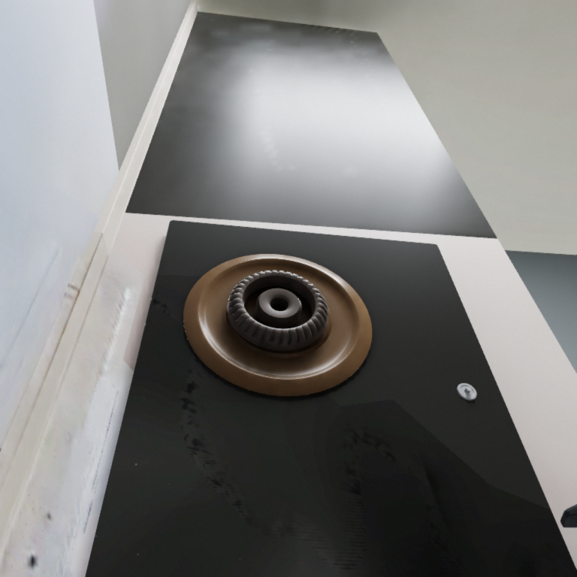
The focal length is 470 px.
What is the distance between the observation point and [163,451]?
1.388 ft

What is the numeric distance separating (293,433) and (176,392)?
0.403 ft

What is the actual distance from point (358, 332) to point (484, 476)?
0.195 metres

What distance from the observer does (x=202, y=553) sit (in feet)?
1.210

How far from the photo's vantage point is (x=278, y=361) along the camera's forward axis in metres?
0.513

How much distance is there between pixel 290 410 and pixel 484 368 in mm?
244

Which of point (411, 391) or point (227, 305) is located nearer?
point (411, 391)

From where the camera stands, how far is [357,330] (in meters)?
0.555

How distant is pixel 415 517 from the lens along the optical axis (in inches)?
16.28

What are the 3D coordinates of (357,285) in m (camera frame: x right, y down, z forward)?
(0.092, -0.005, 0.625)

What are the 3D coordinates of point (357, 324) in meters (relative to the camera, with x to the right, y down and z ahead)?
(0.083, 0.043, 0.562)

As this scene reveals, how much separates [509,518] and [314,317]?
0.880 feet

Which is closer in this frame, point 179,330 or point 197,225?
point 179,330

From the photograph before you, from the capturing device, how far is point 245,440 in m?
0.442

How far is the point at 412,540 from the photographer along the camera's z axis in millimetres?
399

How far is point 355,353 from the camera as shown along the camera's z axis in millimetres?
529

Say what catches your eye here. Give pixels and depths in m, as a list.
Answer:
- stove burner (329, 364): 0.517 m

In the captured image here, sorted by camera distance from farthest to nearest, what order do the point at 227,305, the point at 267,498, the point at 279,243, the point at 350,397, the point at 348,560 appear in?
the point at 279,243 → the point at 227,305 → the point at 350,397 → the point at 267,498 → the point at 348,560
